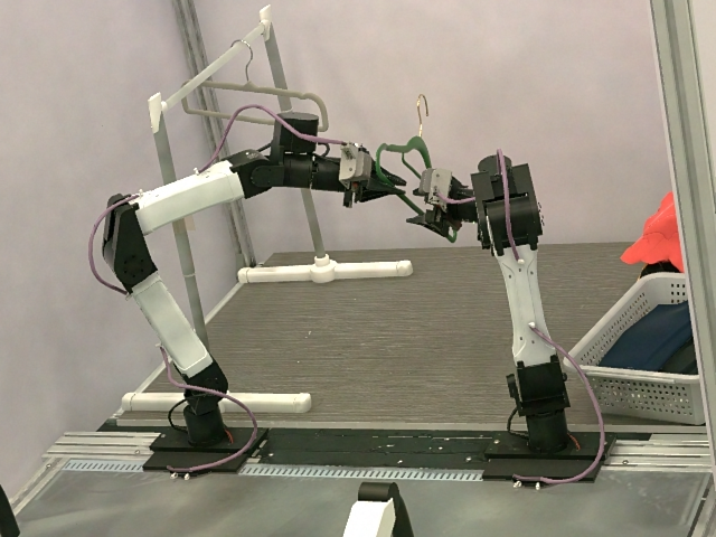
What distance separates the green hanger located at (x=422, y=150) from the camera?
Answer: The camera sees the green hanger located at (x=422, y=150) at a depth of 3.25 m.
What distance separates the beige hanger located at (x=256, y=88) from the camera?
Answer: The camera sees the beige hanger located at (x=256, y=88) at a depth of 3.41 m.
What distance separates the white bin located at (x=660, y=288) from the camera?
Answer: The camera sees the white bin located at (x=660, y=288) at a depth of 3.17 m.
What distance separates the surface at (x=401, y=99) from the camera?
Answer: The camera sees the surface at (x=401, y=99) at a depth of 3.63 m.
What distance separates the surface at (x=160, y=37) from the camera?
Answer: The camera sees the surface at (x=160, y=37) at a depth of 3.66 m.
What distance separates the surface at (x=255, y=267) from the camera?
Answer: The camera sees the surface at (x=255, y=267) at a depth of 3.89 m.
What is the distance between the white bin located at (x=660, y=288) and the green hanger located at (x=422, y=150), measured point to point?
Answer: The straight-line distance between the white bin located at (x=660, y=288) and the green hanger located at (x=422, y=150) is 0.48 m.
